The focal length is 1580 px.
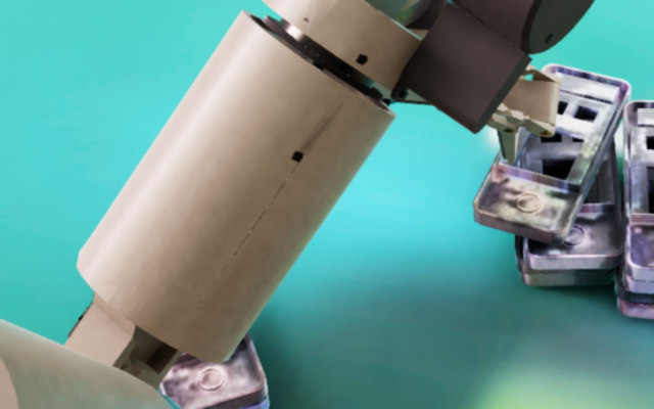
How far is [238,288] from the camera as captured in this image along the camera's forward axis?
570 mm

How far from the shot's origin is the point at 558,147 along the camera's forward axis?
93.4 centimetres

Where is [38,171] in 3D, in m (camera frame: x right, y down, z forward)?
(-0.185, -0.021, 1.012)

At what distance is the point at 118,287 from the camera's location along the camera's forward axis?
1.858ft

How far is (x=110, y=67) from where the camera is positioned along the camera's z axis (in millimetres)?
1072

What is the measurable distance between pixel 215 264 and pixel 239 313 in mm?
25

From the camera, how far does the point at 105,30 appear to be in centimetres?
109.9

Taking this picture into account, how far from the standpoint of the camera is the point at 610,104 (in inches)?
36.89

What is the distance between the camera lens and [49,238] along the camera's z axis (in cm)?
97.2

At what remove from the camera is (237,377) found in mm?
865

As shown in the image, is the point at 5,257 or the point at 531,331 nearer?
the point at 531,331

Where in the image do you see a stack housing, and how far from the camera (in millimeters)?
(601,276), 903 millimeters

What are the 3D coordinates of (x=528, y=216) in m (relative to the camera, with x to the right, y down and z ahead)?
(0.114, 0.007, 0.892)

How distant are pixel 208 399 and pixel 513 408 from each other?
0.543ft

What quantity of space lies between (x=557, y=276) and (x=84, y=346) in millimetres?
392

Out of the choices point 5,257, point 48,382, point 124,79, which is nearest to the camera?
point 48,382

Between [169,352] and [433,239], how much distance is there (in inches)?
13.97

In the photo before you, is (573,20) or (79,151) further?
(79,151)
